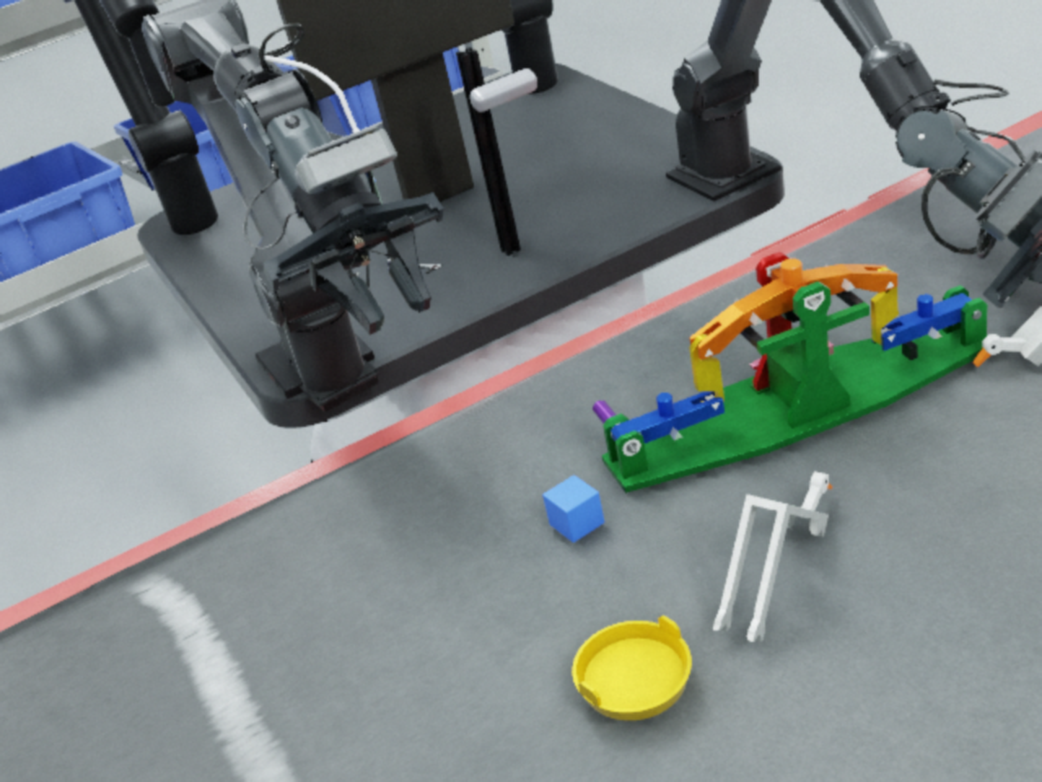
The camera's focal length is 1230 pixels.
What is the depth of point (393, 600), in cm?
104.1
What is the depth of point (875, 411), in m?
1.12
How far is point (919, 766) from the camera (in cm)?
81.4
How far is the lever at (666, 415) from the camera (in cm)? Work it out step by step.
Physical size: about 8.8 cm
Edges: (626, 420), (724, 410)
Size in pixels = sqrt((724 - 626)^2 + (420 - 410)^2) = 99 px
Distance = focal length * physical size / size in pixels = 1230 * 8.8 / 99 = 109.3 cm
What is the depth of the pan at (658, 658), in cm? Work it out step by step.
Physical size: about 8.8 cm
Edges: (581, 694), (686, 645)
Size in pixels = sqrt((686 - 581)^2 + (694 - 645)^2) = 116 px
Distance = focal length * physical size / size in pixels = 1230 * 8.8 / 116 = 93.3 cm
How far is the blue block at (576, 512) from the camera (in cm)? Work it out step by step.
Physical size: about 4.9 cm
Edges: (558, 483), (589, 532)
Size in pixels = sqrt((589 - 558)^2 + (532 - 483)^2) = 58 px
Distance = focal length * physical size / size in pixels = 1230 * 4.9 / 58 = 103.9 cm
